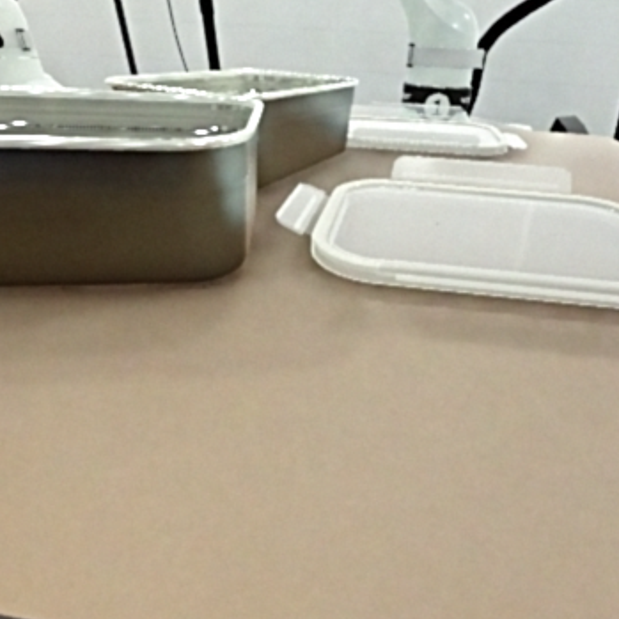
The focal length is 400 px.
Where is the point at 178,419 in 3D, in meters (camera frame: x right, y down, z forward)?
(-0.036, 0.033, 0.118)

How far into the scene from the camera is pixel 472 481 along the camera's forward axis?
0.317 ft

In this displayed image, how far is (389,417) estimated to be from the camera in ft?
0.38

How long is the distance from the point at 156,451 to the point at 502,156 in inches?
16.61

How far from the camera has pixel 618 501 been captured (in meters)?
0.09

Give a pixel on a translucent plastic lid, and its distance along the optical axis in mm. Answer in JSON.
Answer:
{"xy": [477, 213], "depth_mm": 234}

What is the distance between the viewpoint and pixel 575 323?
15.4 centimetres

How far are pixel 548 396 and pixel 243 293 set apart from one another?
0.405 feet

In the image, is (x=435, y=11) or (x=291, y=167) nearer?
(x=291, y=167)

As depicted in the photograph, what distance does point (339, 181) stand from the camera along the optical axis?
31.9cm

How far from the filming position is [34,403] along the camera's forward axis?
12.6cm

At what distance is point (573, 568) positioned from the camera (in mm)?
78

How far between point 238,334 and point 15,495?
7.6 cm

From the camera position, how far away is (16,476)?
10.5 cm

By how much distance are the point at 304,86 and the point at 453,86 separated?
387 millimetres

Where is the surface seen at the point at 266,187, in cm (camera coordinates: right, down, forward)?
(-2.6, -8.6, 30.5)
